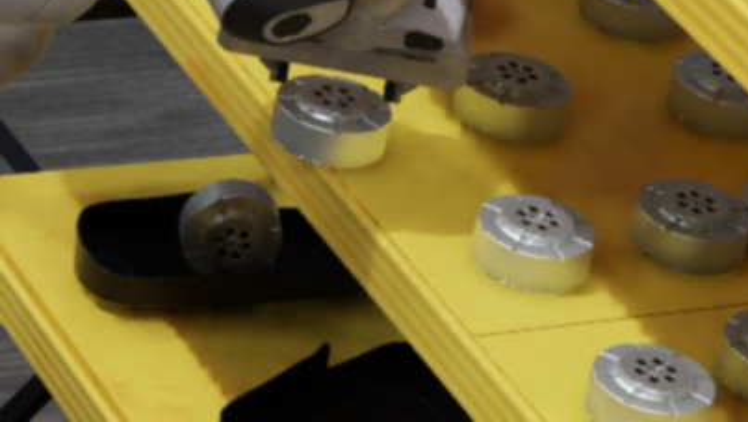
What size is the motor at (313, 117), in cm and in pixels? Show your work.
Actual size ≈ 9.3 cm
Endpoints: (273, 109), (387, 132)
Size in the image = √((387 - 273)² + (132 - 109)²) = 116 px
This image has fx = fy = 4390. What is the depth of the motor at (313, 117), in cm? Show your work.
Distance from the camera = focal length × actual size / size in the image = 4390 × 9.3 / 116 = 352.0 cm
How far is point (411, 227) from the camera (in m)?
3.42
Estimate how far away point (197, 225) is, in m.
4.05
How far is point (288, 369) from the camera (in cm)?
388.2
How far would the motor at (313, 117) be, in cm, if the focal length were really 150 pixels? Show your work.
Distance from the camera = focal length × actual size / size in the image = 150 × 9.3 / 116 = 12.0 cm
